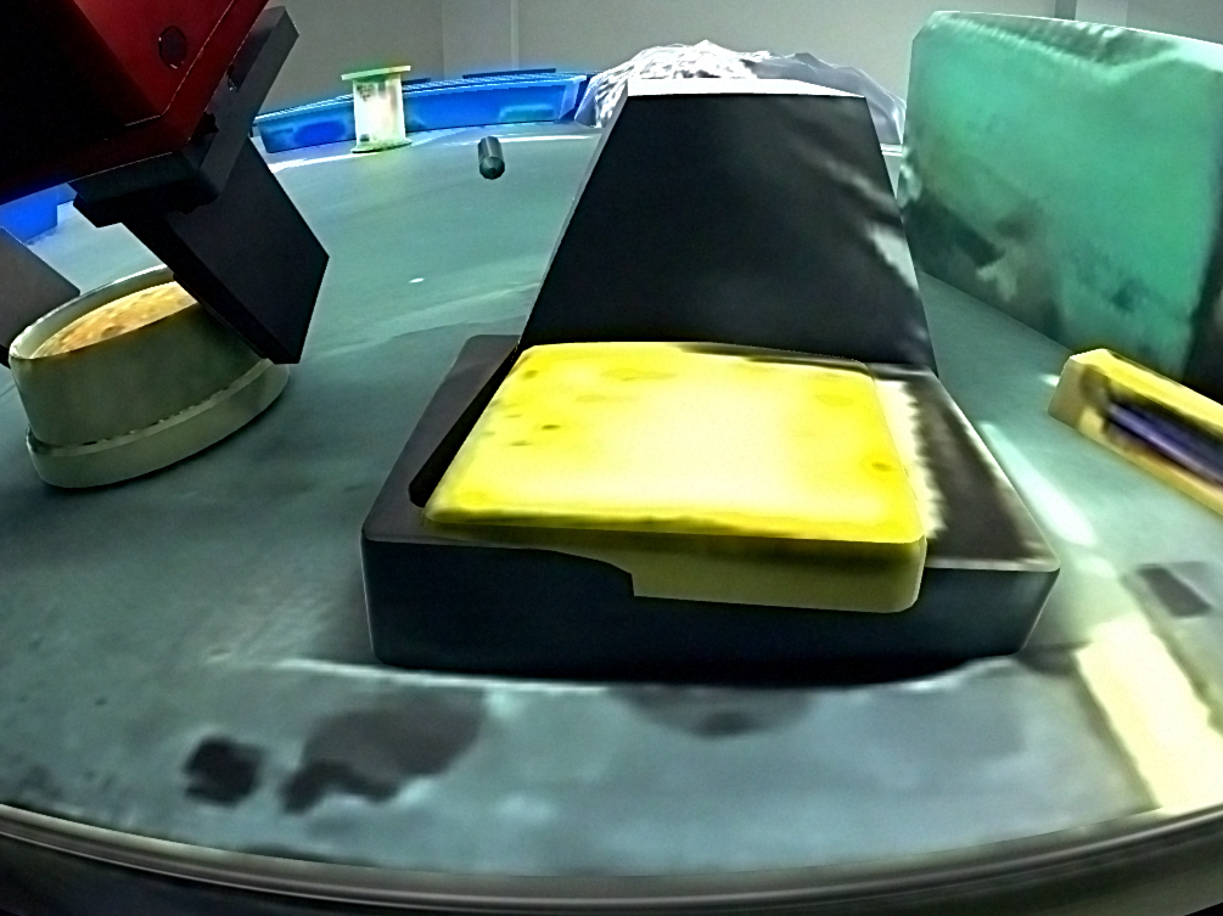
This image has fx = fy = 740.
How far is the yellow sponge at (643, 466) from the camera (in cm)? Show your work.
Actual size ≈ 5.9 cm
Endpoints: (457, 452), (910, 487)
Size in the image = √((910 - 457)² + (487 - 452)²) = 454 px
Depth = focal length · actual size / size in the image = 740 · 5.9 / 454 = 9.6 cm
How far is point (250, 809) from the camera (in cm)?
7.2
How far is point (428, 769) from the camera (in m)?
0.079
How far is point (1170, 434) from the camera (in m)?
0.136
